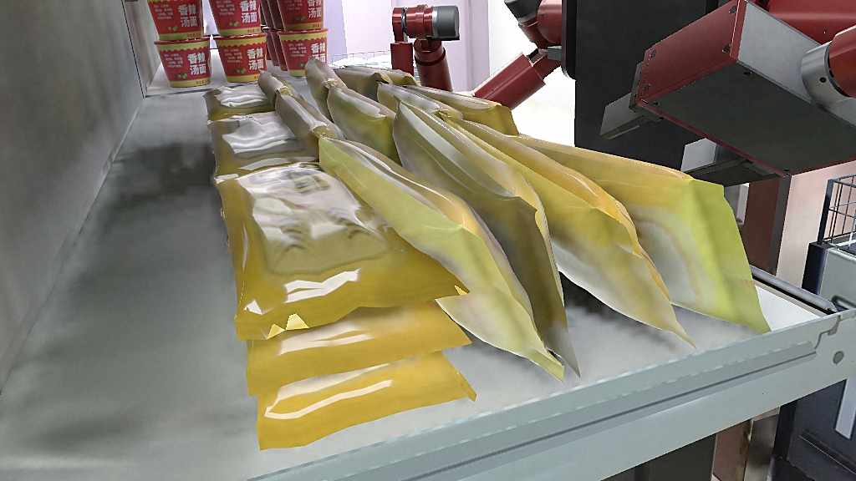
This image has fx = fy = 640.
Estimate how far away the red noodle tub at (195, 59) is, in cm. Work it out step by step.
Physical span ≈ 9.7 cm
Opposite edges: (181, 40), (185, 87)
Span in the image = √((185 - 181)² + (87 - 40)²) = 47 px
Depth = focal length · physical span / span in the image = 640 · 9.7 / 47 = 132.1 cm
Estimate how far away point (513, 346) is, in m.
0.274
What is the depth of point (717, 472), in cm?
167.0
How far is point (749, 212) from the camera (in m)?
1.412
